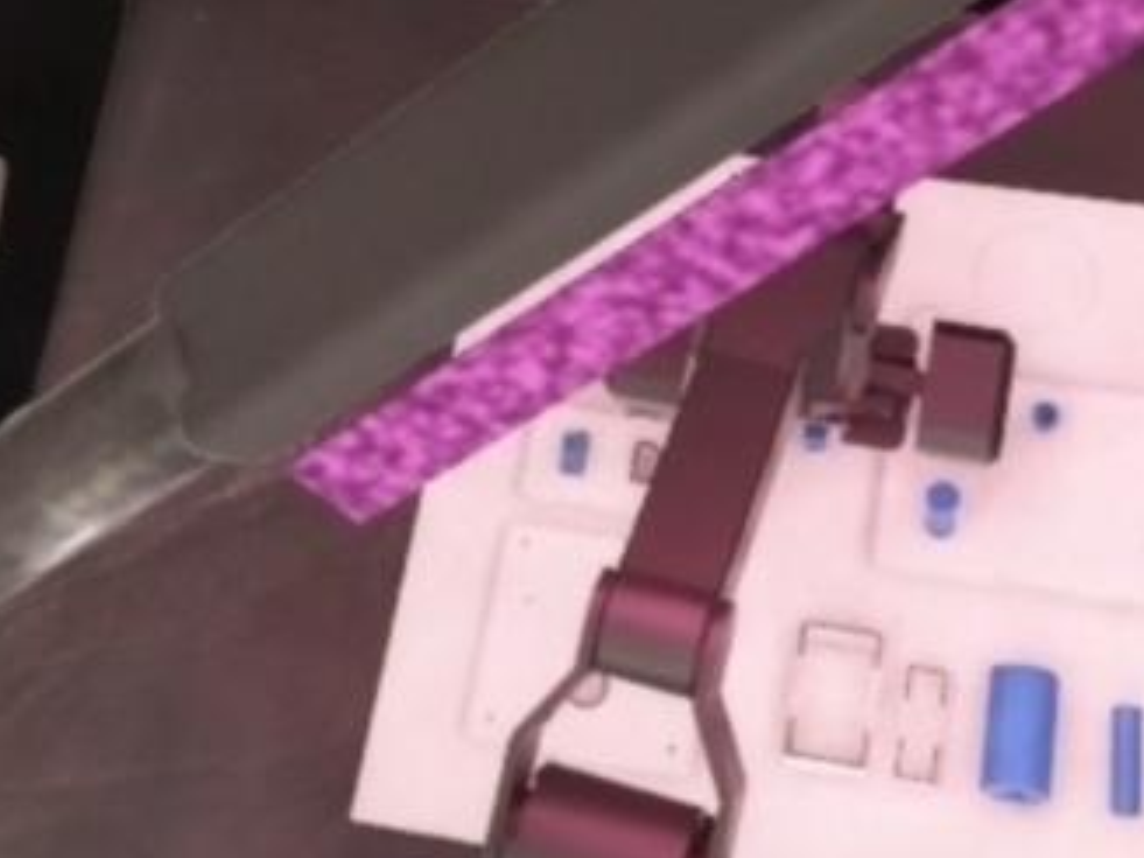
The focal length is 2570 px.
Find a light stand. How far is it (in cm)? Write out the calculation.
Position in the image: (690, 71)
Edges: (521, 21), (648, 209)
Size in pixels = sqrt((648 - 521)**2 + (209 - 21)**2) = 227 px
Actual size ~ 5.6 cm
Distance from the camera = focal length * actual size / size in pixels = 2570 * 5.6 / 227 = 63.4 cm
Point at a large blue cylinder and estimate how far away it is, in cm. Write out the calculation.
Position in the image: (1019, 709)
Edges: (1014, 801), (1024, 665)
Size in pixels = sqrt((1024 - 1014)**2 + (801 - 665)**2) = 136 px
Actual size ~ 6.2 cm
Distance from the camera = focal length * actual size / size in pixels = 2570 * 6.2 / 136 = 117.2 cm
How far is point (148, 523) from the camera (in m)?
1.352
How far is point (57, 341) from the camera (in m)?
1.411
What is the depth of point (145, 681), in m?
1.311
